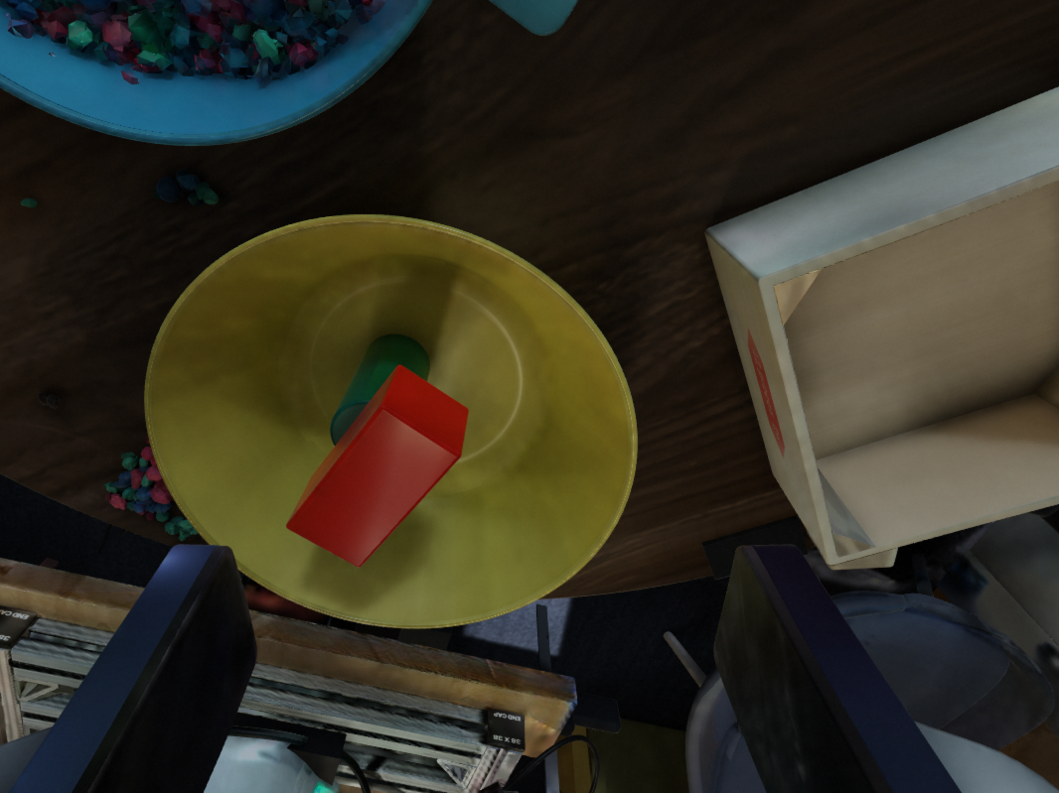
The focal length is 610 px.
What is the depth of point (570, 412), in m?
0.256
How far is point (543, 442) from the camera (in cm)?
27.7
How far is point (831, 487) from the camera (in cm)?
27.3
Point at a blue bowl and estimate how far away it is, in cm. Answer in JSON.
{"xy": [26, 77], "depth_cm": 16.9}
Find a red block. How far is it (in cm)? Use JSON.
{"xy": [375, 484], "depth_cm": 19.2}
